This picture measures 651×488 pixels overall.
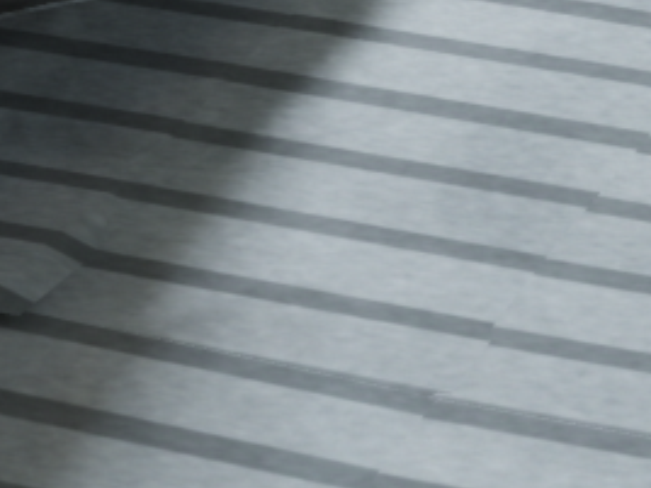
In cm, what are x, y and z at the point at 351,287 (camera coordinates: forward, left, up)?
(75.1, -0.4, -0.6)

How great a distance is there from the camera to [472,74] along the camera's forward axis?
832 mm

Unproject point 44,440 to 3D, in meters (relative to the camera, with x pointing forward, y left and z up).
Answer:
(0.698, 0.038, -0.027)

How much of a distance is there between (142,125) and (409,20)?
0.066m

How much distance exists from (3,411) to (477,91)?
146mm

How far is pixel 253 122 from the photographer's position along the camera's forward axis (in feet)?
2.657

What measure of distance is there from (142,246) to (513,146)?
0.072 m

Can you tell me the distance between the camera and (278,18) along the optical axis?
2.800 ft

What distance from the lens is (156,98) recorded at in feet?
2.683

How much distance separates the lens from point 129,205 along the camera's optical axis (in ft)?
2.546

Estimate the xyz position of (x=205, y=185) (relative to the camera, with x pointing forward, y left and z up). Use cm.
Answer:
(78.4, 1.8, 0.9)

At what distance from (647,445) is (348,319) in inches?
2.21

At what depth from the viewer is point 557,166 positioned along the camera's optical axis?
0.797 metres

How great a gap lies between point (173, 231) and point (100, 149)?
0.118 ft

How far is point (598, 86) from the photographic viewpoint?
2.720 feet

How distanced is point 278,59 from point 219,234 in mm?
74

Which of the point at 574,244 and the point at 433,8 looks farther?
the point at 433,8

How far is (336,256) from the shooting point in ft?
2.499

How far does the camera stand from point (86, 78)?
2.705ft

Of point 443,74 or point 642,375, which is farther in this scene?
point 443,74
